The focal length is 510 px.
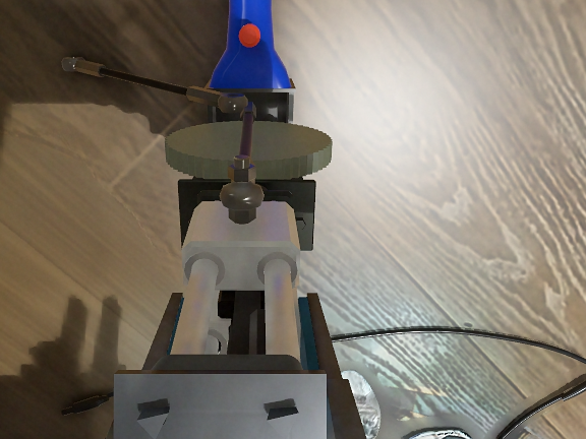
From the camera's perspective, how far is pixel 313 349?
14.7cm

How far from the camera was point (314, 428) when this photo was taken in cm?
6.5

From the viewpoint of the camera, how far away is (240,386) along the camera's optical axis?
0.212 feet

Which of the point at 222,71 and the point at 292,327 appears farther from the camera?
the point at 222,71

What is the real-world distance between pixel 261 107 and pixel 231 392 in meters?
0.298

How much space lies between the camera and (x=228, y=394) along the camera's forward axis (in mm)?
65

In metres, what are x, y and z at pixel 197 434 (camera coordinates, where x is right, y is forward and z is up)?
(-0.012, 0.064, -0.027)

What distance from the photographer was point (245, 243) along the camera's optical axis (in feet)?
0.501

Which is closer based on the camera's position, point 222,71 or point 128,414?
point 128,414

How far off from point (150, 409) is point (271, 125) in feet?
0.804

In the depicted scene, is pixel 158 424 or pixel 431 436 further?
pixel 431 436

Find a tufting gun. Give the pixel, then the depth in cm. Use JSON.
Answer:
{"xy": [262, 151], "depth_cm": 24.2}

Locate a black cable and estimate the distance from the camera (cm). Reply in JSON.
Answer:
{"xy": [365, 334], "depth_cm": 42.3}

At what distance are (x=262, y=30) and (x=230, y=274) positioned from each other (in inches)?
7.29

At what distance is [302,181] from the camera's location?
229mm

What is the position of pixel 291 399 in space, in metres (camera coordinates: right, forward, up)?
(0.000, 0.065, -0.023)

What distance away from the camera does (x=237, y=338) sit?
5.46 inches

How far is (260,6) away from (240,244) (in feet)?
0.615

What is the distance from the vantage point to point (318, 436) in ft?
0.214
